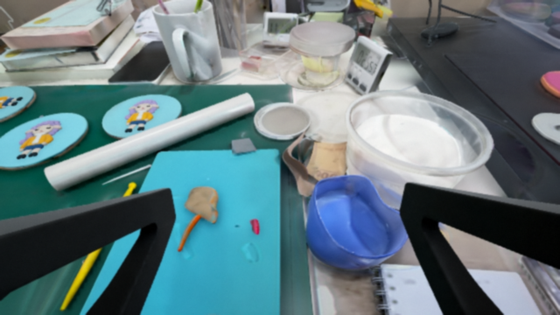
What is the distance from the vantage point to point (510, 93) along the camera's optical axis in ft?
1.075

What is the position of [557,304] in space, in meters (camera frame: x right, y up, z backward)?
(0.188, -0.099, -0.173)

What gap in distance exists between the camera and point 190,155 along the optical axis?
0.273m

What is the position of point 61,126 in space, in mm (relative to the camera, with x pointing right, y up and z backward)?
(-272, 39, -318)

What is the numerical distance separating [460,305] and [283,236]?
15.6 cm

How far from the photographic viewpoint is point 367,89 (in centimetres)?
35.9

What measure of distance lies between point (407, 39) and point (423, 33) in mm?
30

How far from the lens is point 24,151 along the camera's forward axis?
0.283m

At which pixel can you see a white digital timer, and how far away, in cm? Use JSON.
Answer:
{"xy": [373, 65], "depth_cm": 34.7}

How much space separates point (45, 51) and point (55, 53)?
0.019 metres

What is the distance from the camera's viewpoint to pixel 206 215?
213 millimetres

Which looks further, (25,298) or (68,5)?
(68,5)

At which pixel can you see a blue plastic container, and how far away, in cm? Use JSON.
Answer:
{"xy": [353, 209], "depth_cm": 23.4}

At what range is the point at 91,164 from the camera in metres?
0.250

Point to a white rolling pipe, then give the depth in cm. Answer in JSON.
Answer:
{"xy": [140, 143], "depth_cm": 26.9}

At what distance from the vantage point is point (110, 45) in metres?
0.456

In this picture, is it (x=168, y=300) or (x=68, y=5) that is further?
(x=68, y=5)

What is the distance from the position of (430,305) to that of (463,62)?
37.7 centimetres

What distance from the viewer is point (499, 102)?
312mm

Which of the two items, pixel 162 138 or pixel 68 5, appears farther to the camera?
pixel 68 5

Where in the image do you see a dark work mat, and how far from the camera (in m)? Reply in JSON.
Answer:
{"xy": [502, 75], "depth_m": 0.361}
